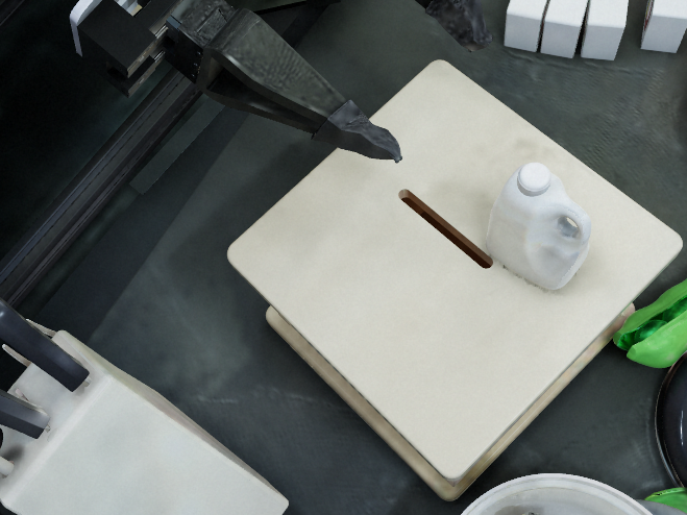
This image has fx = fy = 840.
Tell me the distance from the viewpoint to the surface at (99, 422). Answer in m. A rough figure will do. 0.36 m
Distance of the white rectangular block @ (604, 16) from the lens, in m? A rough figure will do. 0.51 m
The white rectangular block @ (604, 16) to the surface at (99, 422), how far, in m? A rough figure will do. 0.37 m
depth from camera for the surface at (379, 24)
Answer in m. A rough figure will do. 0.57 m
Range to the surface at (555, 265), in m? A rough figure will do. 0.36 m
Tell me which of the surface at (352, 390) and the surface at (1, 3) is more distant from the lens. the surface at (1, 3)
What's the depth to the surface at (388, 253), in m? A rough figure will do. 0.39 m
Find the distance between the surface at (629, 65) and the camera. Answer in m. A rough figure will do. 0.54 m
